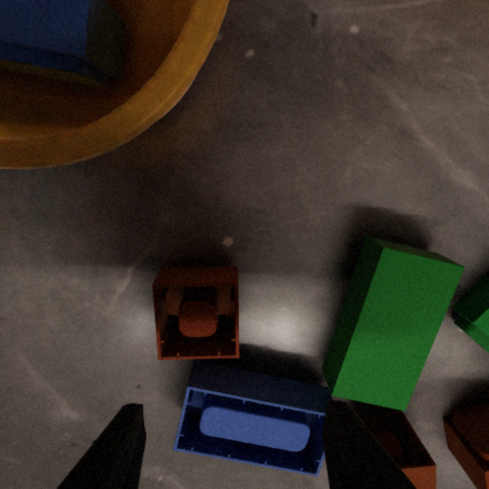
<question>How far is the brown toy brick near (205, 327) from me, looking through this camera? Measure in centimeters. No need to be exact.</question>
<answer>About 14 cm.</answer>
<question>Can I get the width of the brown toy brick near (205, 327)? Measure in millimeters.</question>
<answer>Maybe 31 mm.</answer>
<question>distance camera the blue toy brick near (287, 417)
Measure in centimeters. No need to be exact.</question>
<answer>About 15 cm.</answer>
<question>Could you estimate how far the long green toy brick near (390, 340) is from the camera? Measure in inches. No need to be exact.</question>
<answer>5 in.</answer>
